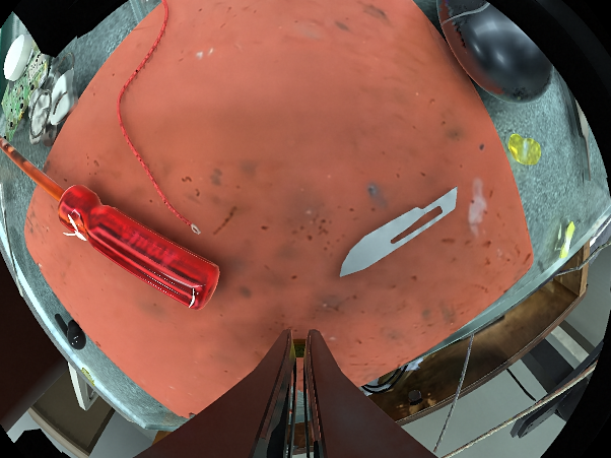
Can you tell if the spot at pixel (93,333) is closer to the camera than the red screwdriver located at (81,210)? No.
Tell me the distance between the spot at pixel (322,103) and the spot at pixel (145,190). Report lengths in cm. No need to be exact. About 8 cm.
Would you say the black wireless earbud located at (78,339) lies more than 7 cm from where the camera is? Yes.
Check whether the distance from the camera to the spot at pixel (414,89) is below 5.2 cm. No.
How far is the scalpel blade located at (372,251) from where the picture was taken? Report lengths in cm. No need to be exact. About 9 cm.
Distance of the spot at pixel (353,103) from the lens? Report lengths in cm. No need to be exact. About 8 cm.
